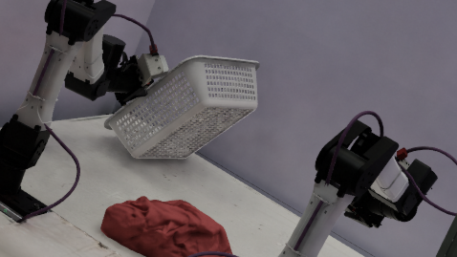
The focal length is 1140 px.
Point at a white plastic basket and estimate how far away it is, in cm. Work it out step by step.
Location: (160, 144)
Endpoints: (127, 149), (253, 61)
Apparent span = sqrt((253 - 127)^2 + (149 - 61)^2) = 154 px
Real span ≈ 37.8 cm
Depth = focal length * real span / apparent span = 1140 * 37.8 / 154 = 279.8 cm
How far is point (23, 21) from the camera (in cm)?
257.0
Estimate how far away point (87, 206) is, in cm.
239.3
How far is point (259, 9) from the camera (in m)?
2.865
